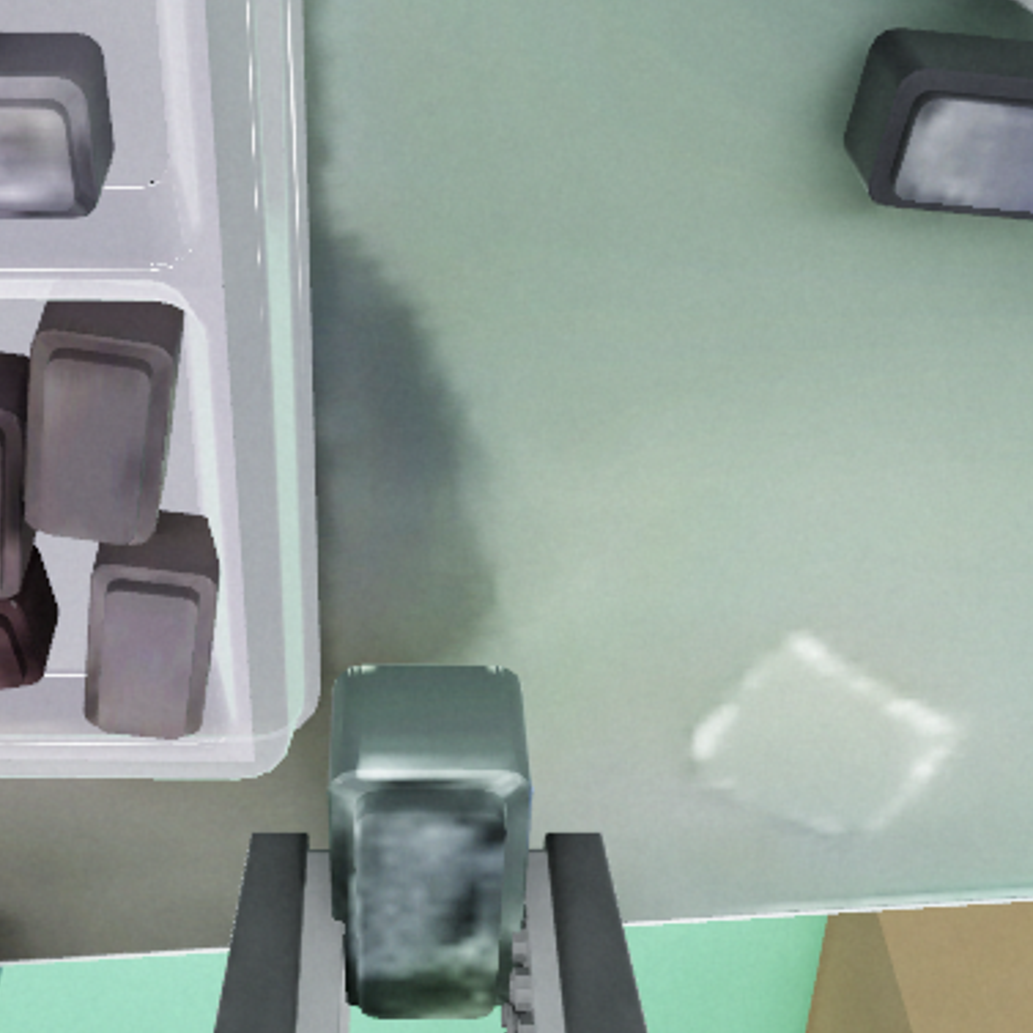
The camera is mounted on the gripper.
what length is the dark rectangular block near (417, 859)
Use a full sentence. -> Judging from the image, the dark rectangular block near (417, 859) is about 28 millimeters long.
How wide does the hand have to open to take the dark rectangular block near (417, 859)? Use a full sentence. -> Measured across, the dark rectangular block near (417, 859) comes to 14 millimeters.
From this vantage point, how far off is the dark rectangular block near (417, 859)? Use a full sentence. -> Measured from the camera, the dark rectangular block near (417, 859) is 107 millimeters away.
